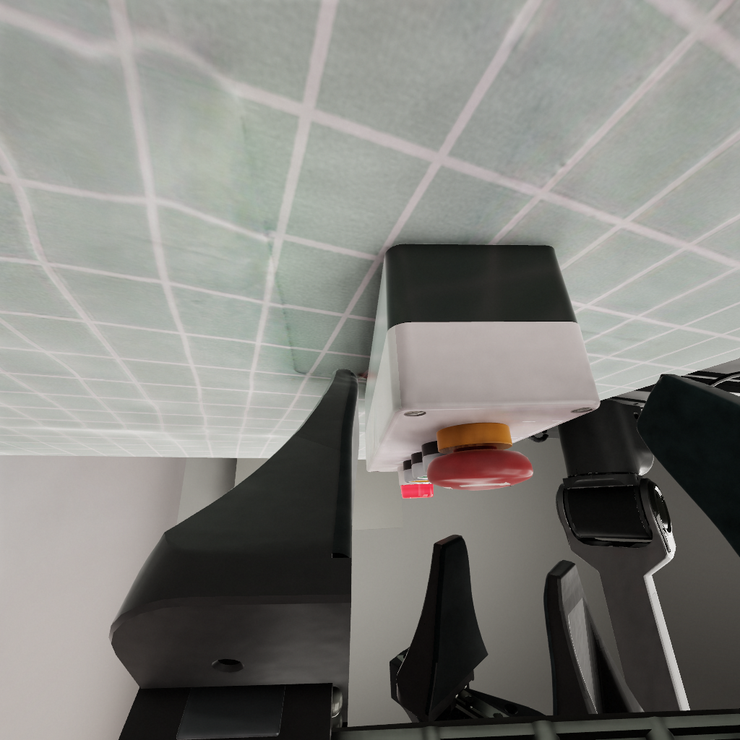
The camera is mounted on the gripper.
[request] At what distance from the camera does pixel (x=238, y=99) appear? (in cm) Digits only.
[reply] 8.2
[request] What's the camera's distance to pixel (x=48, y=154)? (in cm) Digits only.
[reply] 9.3
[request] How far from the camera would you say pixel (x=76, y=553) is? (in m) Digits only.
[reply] 1.004
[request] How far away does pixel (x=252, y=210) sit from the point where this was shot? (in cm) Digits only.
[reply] 11.2
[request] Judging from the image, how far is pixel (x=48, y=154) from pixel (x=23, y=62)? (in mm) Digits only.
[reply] 23
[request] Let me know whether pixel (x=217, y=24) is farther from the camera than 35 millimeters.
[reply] yep
